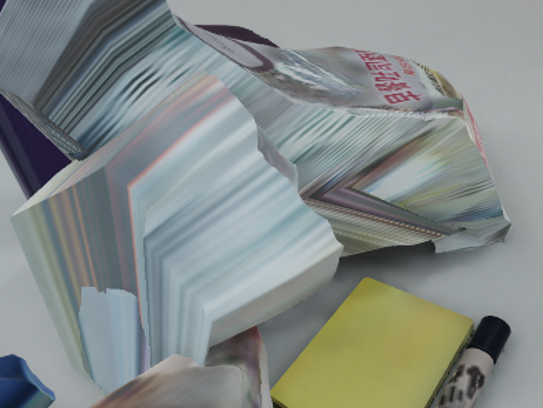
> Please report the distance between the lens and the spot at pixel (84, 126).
Approximately 25.4 centimeters.
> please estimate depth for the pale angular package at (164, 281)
Approximately 22.4 centimeters.
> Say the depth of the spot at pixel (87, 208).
Approximately 24.9 centimeters.
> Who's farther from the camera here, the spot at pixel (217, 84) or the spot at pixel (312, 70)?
The spot at pixel (312, 70).
